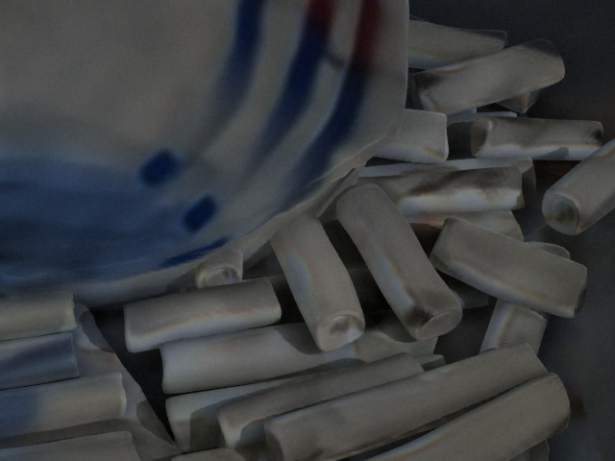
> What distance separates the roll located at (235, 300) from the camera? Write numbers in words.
seven hundred fifty-four millimetres
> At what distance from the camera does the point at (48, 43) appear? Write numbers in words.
seven hundred seventy-three millimetres
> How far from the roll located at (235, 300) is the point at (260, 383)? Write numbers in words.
thirty-three millimetres
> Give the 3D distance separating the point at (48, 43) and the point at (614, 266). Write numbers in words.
two hundred fifteen millimetres
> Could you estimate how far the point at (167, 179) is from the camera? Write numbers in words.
seven hundred forty-four millimetres
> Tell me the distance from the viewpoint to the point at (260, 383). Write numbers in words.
seven hundred thirty-eight millimetres
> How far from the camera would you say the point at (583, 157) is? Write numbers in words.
eight hundred twenty-five millimetres
